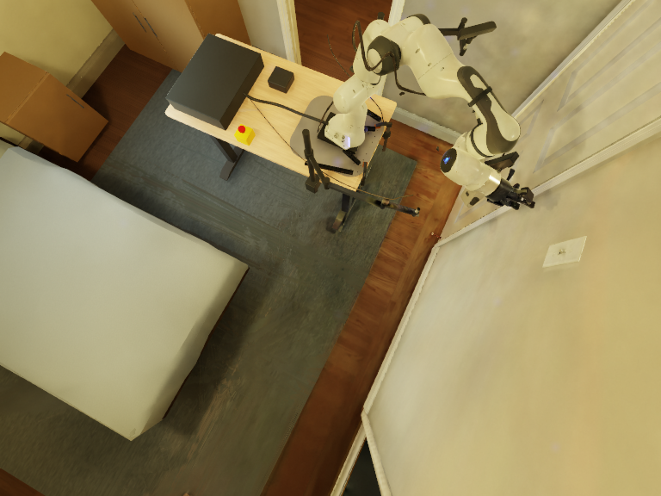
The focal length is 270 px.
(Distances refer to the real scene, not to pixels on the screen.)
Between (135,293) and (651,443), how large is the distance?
1.99 m

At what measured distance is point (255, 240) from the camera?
2163 mm

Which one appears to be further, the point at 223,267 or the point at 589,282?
the point at 223,267

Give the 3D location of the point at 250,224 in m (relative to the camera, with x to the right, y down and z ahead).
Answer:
(-0.658, -0.195, 2.191)

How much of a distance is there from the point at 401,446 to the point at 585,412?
859mm

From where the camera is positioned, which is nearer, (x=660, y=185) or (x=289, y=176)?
(x=660, y=185)

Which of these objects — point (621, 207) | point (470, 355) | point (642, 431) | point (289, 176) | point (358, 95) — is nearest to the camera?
point (642, 431)

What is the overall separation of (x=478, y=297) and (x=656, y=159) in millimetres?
668

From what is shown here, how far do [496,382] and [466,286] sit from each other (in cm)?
56.2

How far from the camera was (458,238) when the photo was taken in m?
1.72

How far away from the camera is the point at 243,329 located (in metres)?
2.02

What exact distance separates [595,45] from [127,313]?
2712 mm

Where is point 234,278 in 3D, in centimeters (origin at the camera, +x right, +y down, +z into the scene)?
(-60.6, 19.3, 167.4)

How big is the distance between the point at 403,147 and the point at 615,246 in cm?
190.9

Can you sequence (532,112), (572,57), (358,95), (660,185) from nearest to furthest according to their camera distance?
(660,185)
(358,95)
(572,57)
(532,112)

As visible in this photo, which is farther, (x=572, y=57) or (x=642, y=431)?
(x=572, y=57)

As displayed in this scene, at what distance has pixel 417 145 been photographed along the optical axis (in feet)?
7.68

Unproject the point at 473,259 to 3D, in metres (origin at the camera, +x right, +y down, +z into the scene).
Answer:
(0.733, 0.059, 1.356)

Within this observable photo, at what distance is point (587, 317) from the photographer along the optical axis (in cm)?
62.8

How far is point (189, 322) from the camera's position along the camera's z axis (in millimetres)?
1513

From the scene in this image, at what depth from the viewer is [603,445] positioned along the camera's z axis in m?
0.48

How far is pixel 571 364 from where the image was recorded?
0.61 meters

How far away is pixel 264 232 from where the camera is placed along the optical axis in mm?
2178
